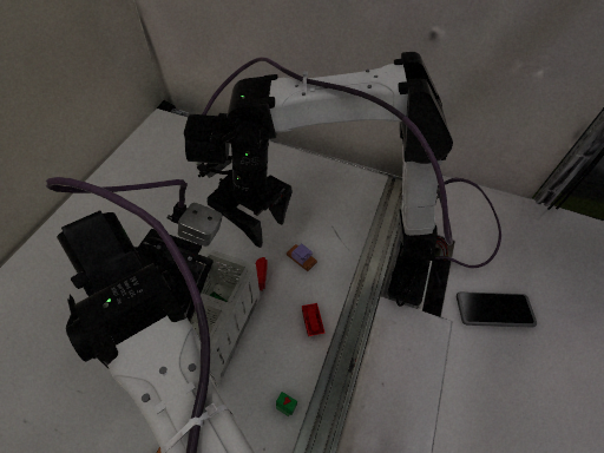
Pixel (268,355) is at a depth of 0.758 m.
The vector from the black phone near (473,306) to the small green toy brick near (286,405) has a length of 0.430 m.
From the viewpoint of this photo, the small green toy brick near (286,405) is 0.677 m away.
